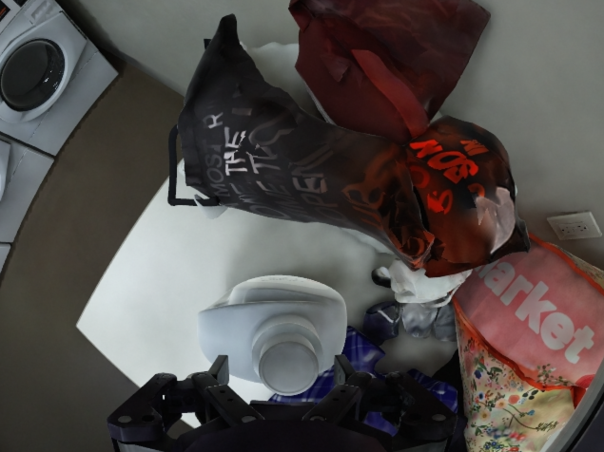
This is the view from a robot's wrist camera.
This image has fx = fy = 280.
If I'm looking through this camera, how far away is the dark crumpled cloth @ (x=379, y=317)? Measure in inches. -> It's 18 inches away.
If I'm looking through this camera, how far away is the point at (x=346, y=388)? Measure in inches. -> It's 5 inches away.
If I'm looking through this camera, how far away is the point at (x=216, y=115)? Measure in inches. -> It's 11 inches away.
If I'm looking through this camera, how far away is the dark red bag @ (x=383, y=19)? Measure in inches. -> It's 11 inches away.
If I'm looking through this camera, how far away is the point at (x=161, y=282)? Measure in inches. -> It's 18 inches away.
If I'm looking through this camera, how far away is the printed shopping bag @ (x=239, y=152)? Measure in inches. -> It's 10 inches away.
